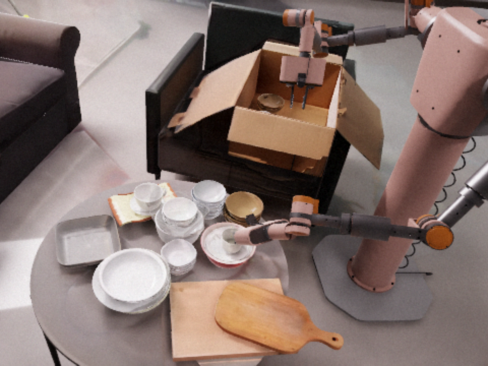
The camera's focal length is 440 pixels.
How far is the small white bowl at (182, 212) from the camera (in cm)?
144.9
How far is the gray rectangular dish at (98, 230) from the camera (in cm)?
137.5
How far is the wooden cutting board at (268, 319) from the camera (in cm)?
118.5
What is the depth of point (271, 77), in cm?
227.1
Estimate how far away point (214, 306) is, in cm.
126.0
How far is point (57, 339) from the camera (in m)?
1.18
